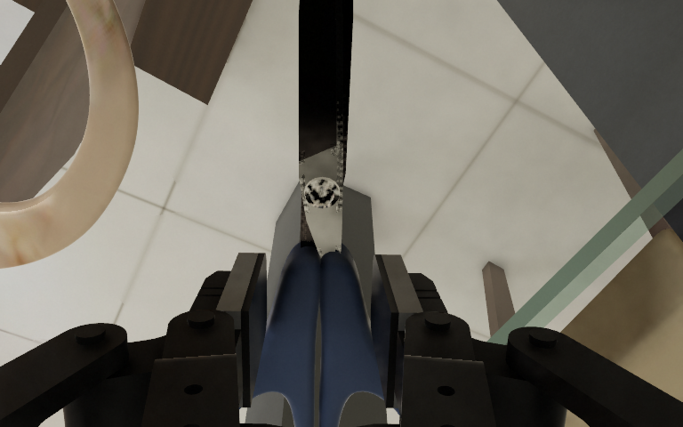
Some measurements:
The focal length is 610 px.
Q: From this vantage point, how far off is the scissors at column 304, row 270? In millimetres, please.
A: 150
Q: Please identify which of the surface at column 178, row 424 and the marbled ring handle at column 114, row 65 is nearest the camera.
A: surface at column 178, row 424
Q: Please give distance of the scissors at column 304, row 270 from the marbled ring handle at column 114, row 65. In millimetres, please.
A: 91
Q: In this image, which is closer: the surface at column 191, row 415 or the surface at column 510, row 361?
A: surface at column 191, row 415
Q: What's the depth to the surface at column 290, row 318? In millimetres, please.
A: 159
